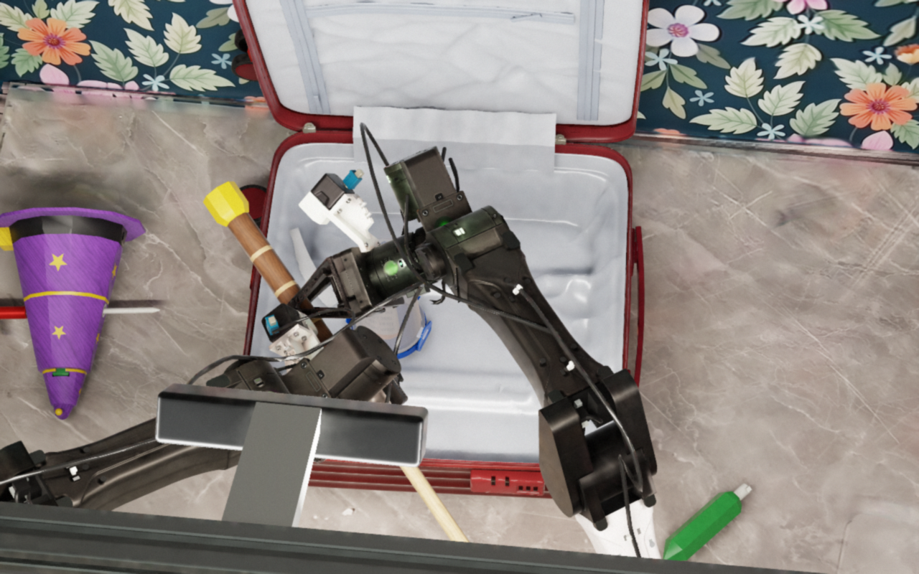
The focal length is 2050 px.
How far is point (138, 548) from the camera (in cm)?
113.6
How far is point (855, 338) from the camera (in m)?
2.33
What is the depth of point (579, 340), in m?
2.27
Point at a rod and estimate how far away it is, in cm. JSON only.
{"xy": [448, 524], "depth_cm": 206.3}
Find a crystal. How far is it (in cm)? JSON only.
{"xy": [680, 539], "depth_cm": 217.3}
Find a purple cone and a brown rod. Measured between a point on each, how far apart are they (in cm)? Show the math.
Purple cone: at (79, 241), depth ≈ 226.7 cm
Brown rod: at (265, 261), depth ≈ 210.1 cm
Difference in the image plane ≈ 22.3 cm
Depth difference = 226.7 − 210.1 = 16.6 cm
Total distance = √(difference in the image plane² + depth difference²) = √(22.3² + 16.6²) = 27.8 cm
